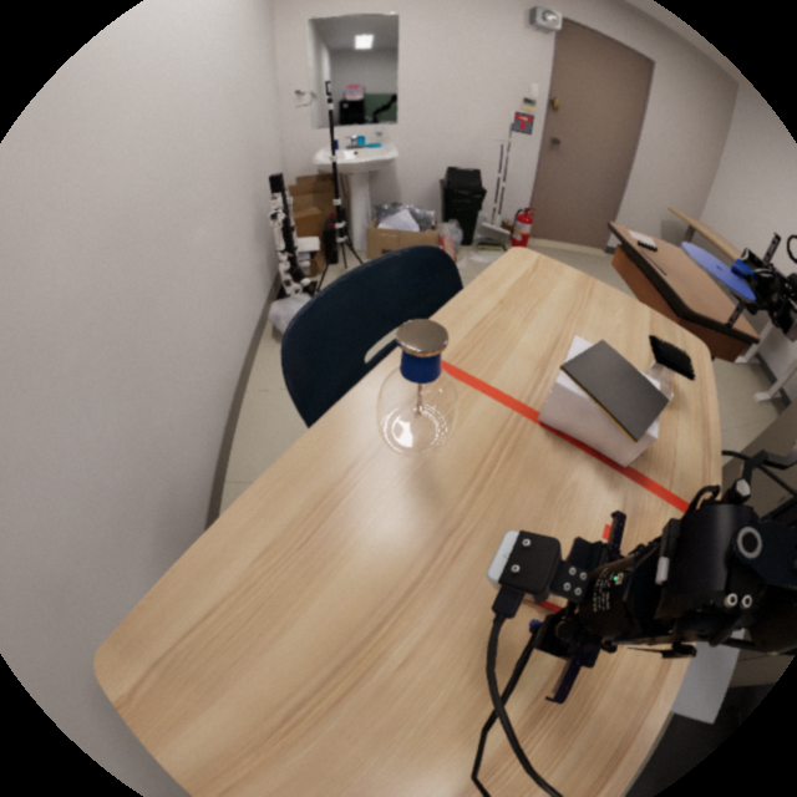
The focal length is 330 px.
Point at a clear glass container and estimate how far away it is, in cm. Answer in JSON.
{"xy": [401, 415], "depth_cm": 32.7}
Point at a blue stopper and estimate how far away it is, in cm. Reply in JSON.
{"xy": [425, 366], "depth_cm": 29.7}
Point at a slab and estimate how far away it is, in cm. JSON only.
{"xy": [635, 416], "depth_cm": 32.4}
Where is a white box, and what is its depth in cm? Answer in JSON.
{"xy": [595, 427], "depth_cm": 36.7}
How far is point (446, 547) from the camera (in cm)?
32.0
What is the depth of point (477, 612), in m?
0.27
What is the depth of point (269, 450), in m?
1.22
